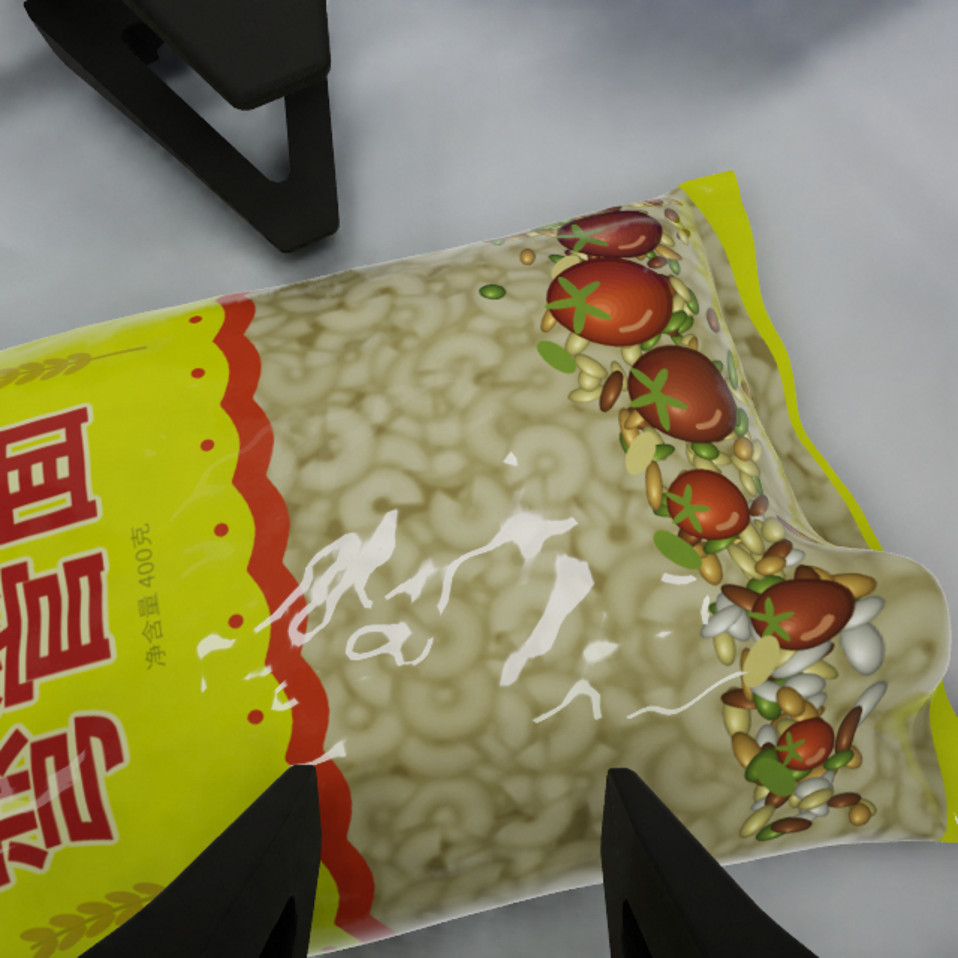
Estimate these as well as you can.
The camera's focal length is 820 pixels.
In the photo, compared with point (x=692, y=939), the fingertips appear higher.
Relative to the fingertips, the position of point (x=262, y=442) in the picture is higher.
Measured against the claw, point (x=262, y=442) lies left.
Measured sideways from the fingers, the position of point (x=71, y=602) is 0.065 m to the left.
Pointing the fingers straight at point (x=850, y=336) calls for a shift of 0.091 m to the right and 0.034 m up.
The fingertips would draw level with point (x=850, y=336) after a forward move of 0.113 m.
